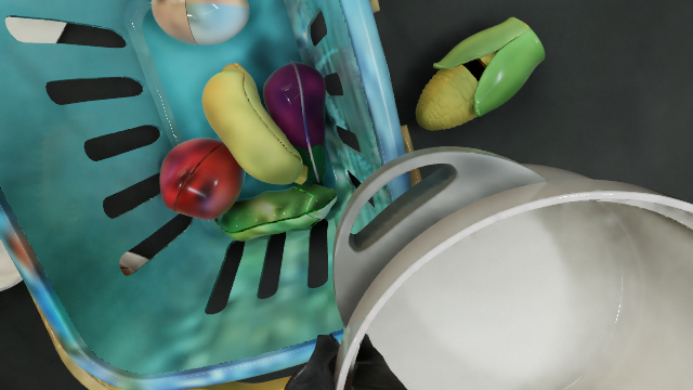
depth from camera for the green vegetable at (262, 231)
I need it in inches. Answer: 11.7 inches
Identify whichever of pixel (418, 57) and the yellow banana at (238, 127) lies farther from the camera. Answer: pixel (418, 57)
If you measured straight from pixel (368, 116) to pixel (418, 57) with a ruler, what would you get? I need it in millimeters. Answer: 136 millimeters
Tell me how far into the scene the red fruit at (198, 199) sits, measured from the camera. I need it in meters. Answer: 0.261 meters
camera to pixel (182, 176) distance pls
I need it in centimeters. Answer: 25.6 centimeters
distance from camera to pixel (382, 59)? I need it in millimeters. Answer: 168 millimeters
